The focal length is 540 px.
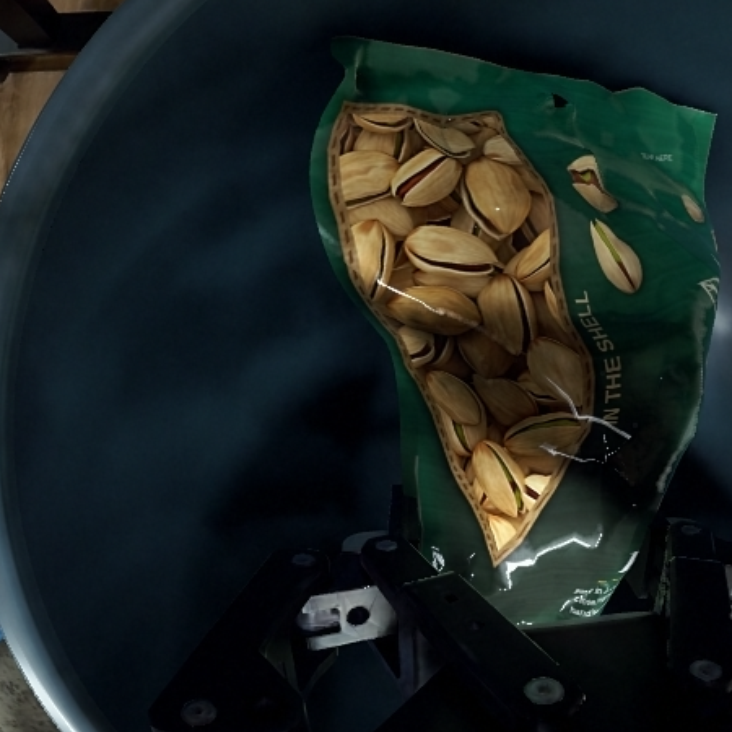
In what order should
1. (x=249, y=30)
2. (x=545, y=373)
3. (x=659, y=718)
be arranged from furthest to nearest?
(x=545, y=373), (x=249, y=30), (x=659, y=718)

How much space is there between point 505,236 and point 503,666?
87 millimetres

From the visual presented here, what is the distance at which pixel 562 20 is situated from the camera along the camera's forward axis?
0.130 meters

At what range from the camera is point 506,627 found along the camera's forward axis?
0.076 meters

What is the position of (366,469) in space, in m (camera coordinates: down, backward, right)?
(0.041, -0.214, 0.000)

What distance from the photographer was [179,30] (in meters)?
0.069

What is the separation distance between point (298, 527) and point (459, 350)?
0.102 m

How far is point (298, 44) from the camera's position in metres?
0.104

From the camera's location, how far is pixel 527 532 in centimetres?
12.7

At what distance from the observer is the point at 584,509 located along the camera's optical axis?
0.401ft

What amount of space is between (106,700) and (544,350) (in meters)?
0.121

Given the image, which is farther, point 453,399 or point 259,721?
point 453,399

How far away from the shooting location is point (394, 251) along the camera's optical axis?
0.373ft

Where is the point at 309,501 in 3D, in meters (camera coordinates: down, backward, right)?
(0.050, -0.195, -0.021)

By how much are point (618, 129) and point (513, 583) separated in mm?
141

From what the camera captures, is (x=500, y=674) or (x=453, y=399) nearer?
(x=500, y=674)

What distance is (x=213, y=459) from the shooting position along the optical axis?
0.159m
